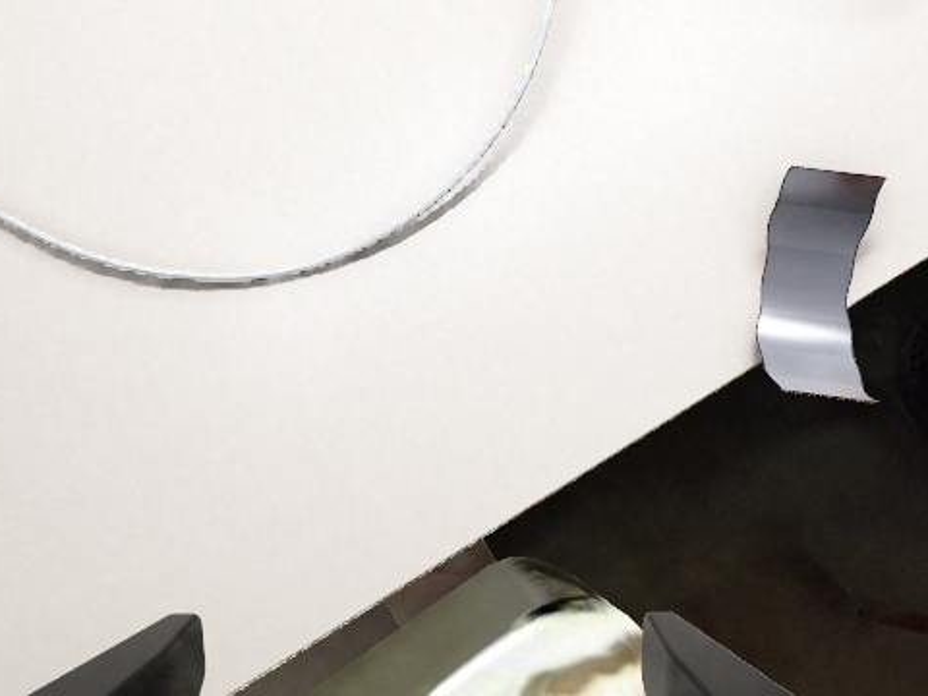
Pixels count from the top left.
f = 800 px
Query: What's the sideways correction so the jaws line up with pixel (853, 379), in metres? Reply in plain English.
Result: Compared with the fingertips, pixel (853, 379) sits off to the side by 0.126 metres to the right.
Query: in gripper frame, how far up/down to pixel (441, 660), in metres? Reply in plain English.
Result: The up/down offset of pixel (441, 660) from the tool axis, in the gripper's frame, is 0.131 metres down.
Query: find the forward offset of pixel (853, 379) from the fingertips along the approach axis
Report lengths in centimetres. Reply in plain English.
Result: The forward offset of pixel (853, 379) from the gripper's fingertips along the approach axis is 13.6 centimetres.
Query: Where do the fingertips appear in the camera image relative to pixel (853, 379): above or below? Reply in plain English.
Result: The fingertips appear below pixel (853, 379) in the camera image.
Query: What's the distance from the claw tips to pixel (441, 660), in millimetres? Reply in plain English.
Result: From the end effector fingertips to pixel (441, 660) it is 228 millimetres.
